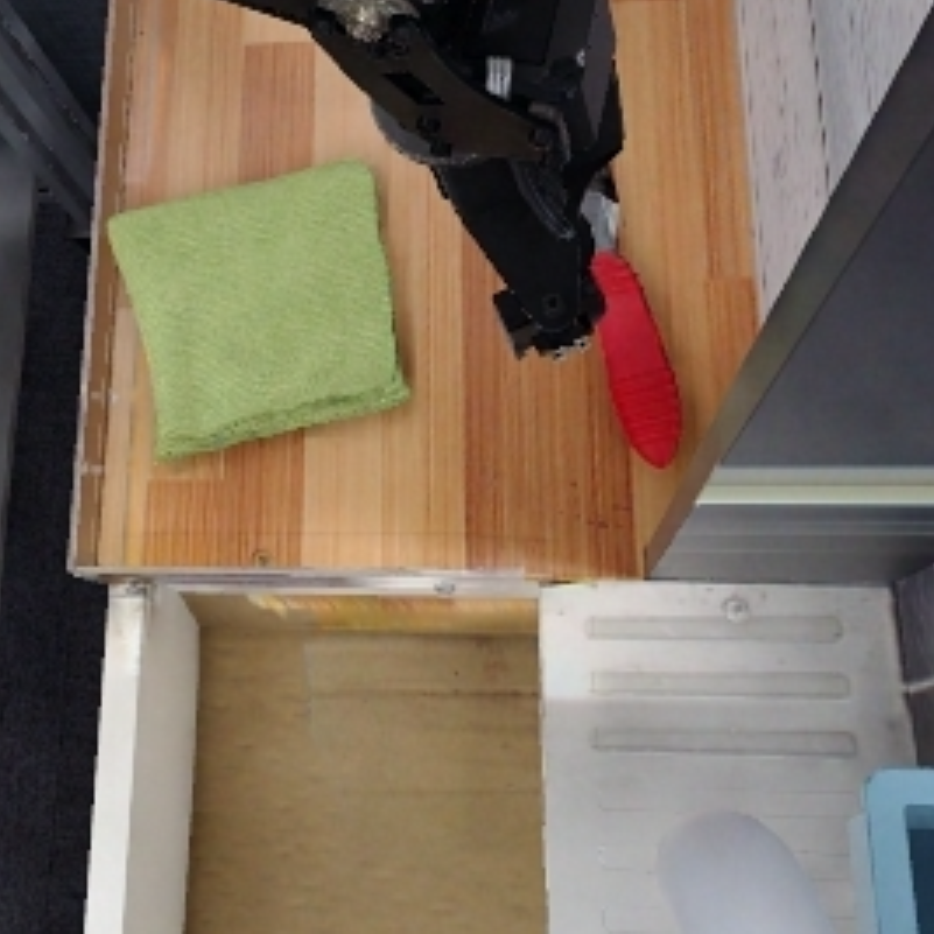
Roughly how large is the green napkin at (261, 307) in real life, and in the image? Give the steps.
Real span ≈ 9.9 cm
Endpoints: (140, 334), (391, 280)
Span in the image = √((391 − 140)² + (334 − 280)²) = 257 px
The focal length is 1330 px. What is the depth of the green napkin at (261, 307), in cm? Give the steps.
Distance from the camera = focal length × real span ÷ span in the image = 1330 × 9.9 ÷ 257 = 51.2 cm
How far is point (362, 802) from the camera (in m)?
0.56
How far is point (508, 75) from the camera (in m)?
0.26
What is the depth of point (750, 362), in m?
0.25
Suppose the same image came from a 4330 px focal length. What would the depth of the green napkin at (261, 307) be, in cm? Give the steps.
Distance from the camera = focal length × real span ÷ span in the image = 4330 × 9.9 ÷ 257 = 166.8 cm
